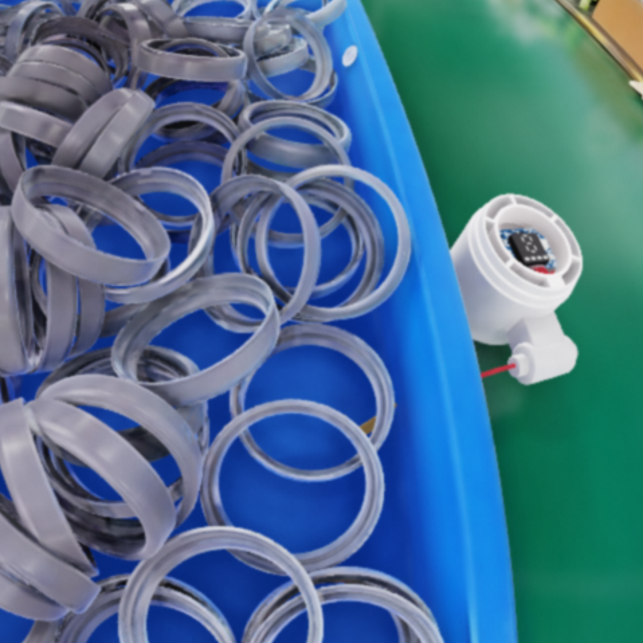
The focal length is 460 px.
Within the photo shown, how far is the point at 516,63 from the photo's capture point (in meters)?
0.377

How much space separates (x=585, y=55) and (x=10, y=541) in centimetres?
66.0

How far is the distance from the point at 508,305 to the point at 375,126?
0.108 meters

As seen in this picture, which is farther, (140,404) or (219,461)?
(219,461)

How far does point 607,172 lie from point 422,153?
0.174m

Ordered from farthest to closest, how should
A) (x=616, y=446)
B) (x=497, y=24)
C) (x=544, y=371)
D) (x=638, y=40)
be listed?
(x=638, y=40) → (x=497, y=24) → (x=616, y=446) → (x=544, y=371)

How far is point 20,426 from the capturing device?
101 mm

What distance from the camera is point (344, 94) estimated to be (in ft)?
0.849

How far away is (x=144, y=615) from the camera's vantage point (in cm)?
11.6

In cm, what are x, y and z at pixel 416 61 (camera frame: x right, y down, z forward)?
(8.3, -21.6, 33.9)

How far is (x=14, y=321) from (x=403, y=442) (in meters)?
0.140

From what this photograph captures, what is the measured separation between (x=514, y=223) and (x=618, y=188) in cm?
18.9

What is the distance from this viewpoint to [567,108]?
0.353 metres

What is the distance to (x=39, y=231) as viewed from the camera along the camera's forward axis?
0.115 metres

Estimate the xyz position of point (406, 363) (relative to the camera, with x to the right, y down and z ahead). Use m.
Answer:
(0.032, 0.016, 0.174)

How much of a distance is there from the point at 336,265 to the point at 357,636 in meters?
0.155

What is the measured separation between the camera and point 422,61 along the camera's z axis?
0.340 meters

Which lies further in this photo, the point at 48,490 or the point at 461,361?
the point at 461,361

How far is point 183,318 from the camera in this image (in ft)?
0.601

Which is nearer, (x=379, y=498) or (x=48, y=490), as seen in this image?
(x=48, y=490)

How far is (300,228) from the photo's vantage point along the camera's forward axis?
0.215 m

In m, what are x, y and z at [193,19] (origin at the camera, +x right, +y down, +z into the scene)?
(-0.082, -0.196, 0.248)

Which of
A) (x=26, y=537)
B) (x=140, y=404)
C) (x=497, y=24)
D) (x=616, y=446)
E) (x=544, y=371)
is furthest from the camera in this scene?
(x=497, y=24)
